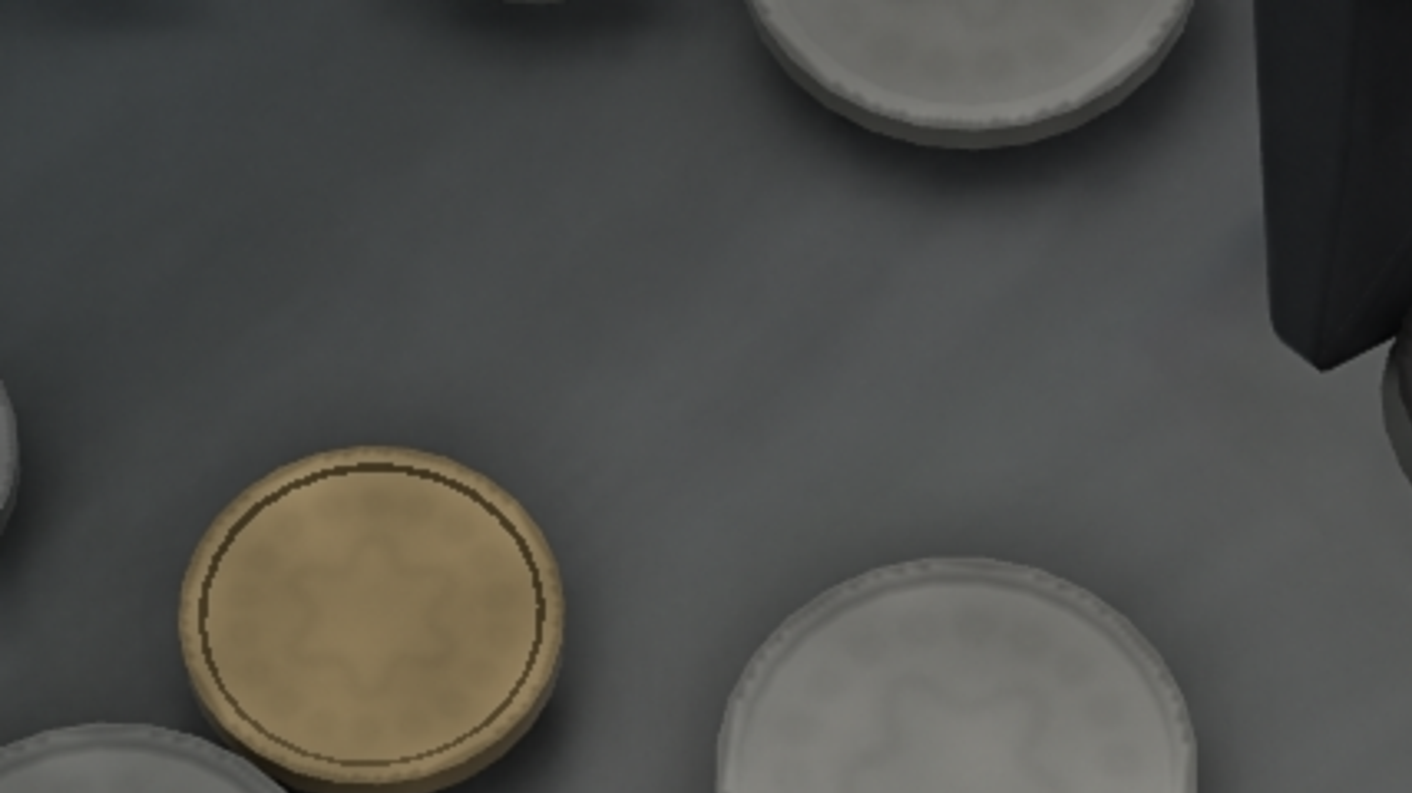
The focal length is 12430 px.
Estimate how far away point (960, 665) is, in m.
0.647
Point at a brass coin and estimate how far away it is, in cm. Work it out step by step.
Position in the image: (457, 603)
Opposite edges: (178, 624), (565, 624)
Size in the image = 565 - 178 = 387 px
Actual size ≈ 2.0 cm
Depth = focal length · actual size / size in the image = 12430 · 2.0 / 387 = 64.2 cm
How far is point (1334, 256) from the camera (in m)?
0.542
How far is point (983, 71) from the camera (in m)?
0.663
